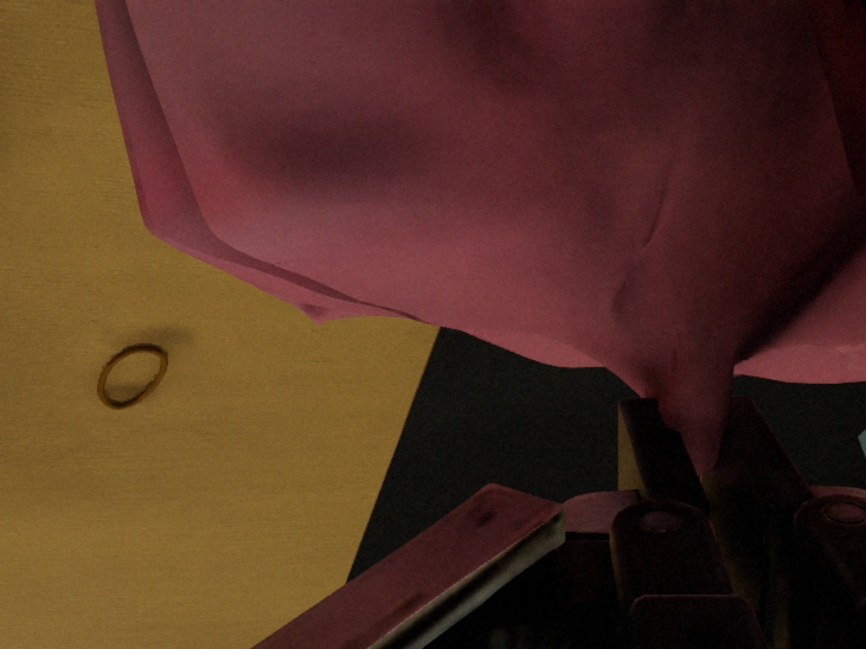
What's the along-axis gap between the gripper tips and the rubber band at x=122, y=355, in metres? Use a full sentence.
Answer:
The remaining forward travel before the fingers are even with the rubber band at x=122, y=355 is 0.28m.
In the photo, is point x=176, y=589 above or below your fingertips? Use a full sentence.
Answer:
In the photo, point x=176, y=589 is below the fingertips.
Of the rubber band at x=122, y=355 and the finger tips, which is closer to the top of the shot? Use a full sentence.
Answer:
The rubber band at x=122, y=355 is closer to the top edge than the finger tips.
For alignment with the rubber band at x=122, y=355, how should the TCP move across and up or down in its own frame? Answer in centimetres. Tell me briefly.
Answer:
Move 18cm left and 9cm down.
